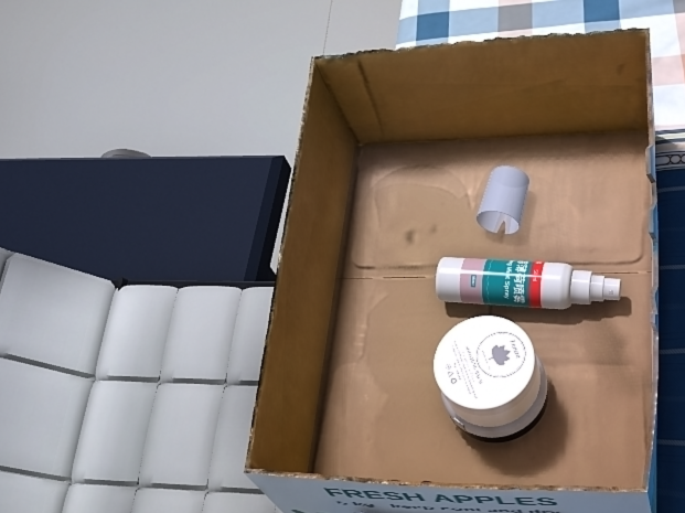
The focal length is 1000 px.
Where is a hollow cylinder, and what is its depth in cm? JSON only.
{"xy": [503, 202], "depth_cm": 76.8}
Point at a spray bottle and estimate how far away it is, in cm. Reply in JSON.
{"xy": [555, 276], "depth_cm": 72.7}
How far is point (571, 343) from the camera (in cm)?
73.8
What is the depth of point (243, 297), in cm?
110.7
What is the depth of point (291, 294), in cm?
71.8
